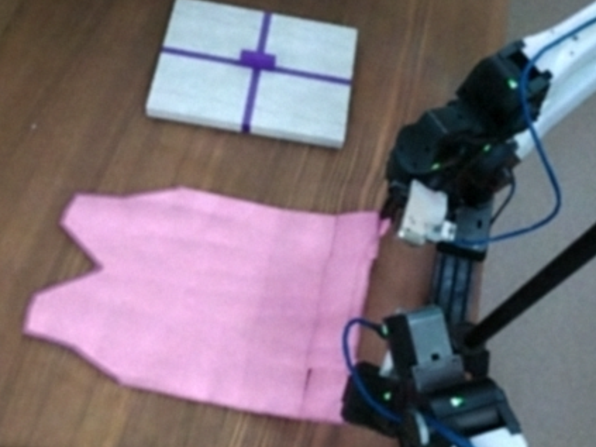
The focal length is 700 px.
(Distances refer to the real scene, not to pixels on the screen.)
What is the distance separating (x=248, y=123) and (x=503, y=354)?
1024 millimetres

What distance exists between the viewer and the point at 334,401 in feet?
2.816

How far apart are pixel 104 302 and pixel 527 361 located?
119.5 centimetres

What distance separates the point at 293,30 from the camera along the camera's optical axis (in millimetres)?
1186

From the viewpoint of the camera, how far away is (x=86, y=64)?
3.736ft

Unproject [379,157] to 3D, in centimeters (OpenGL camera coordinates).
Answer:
(13.1, 10.4, -110.6)

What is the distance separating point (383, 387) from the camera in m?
0.726

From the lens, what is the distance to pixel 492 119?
0.781 meters

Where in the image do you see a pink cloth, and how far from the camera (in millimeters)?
(145, 313), 945 millimeters

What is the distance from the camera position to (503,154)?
35.50 inches

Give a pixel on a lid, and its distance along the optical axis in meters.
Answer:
(238, 51), 1.153 meters

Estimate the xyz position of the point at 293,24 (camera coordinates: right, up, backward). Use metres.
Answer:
(-0.005, 0.332, -1.192)

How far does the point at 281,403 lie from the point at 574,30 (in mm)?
567

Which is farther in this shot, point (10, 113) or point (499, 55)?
point (10, 113)

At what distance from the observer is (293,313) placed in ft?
3.135

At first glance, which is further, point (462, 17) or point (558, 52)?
point (462, 17)

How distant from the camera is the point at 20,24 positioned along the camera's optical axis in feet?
3.817

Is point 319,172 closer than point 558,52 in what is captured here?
No

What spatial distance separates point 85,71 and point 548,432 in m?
1.328
